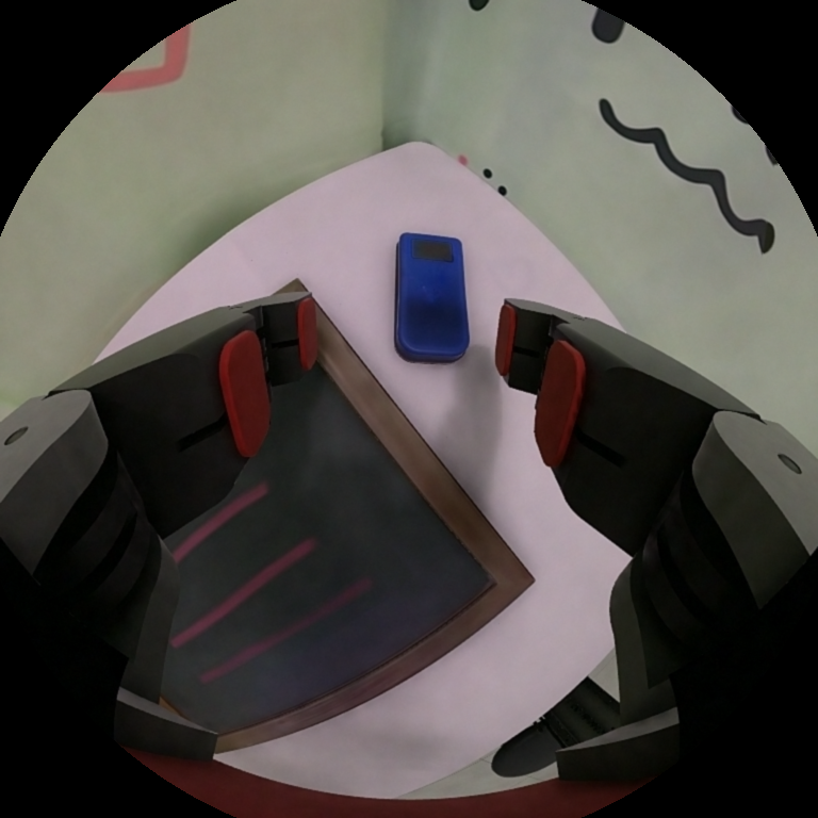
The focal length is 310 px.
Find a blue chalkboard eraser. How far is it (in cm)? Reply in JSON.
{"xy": [441, 333], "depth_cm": 21.3}
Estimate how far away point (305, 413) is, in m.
0.20
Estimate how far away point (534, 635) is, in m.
0.21
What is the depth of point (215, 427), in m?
0.07
